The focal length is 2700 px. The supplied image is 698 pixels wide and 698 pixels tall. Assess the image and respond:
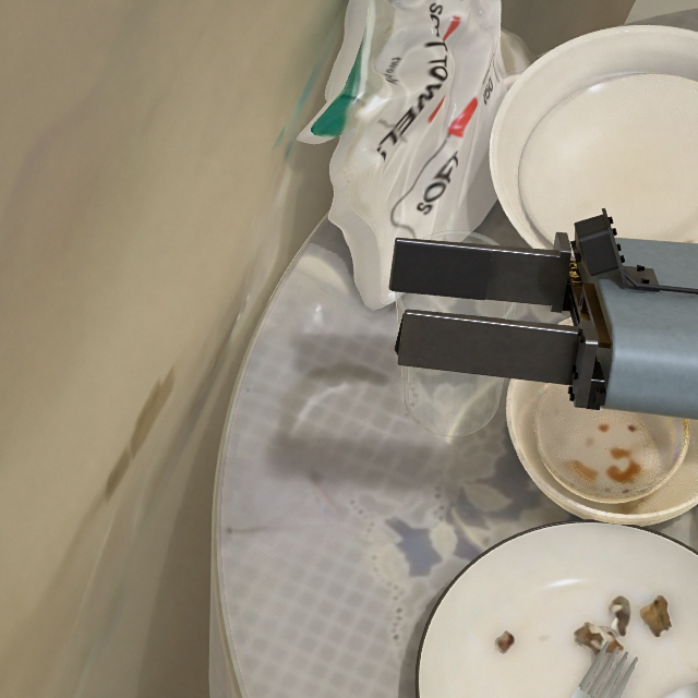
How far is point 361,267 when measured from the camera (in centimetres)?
167.9

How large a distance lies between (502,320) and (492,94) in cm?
38.2

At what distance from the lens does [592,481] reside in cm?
161.3

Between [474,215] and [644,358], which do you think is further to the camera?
[474,215]

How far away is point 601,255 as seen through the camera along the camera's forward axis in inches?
54.94

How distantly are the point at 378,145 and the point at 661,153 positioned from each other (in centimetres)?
18.1

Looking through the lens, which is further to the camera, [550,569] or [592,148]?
[592,148]

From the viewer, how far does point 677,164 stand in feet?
5.50

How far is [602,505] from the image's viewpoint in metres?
1.61

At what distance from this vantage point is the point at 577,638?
156.0 centimetres

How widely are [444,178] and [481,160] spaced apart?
42mm

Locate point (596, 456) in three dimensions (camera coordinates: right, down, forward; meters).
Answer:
(0.148, 0.064, 1.621)

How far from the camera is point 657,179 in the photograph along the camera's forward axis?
167.3 cm

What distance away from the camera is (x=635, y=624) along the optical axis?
156.8cm

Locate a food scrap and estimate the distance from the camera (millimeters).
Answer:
(623,613), 1566 millimeters

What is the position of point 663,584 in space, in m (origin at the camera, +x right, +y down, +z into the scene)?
(0.183, 0.137, 1.574)

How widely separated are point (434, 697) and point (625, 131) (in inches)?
15.49

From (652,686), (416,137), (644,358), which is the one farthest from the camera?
(416,137)

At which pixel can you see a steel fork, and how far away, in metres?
(598, 681), 1.543 metres
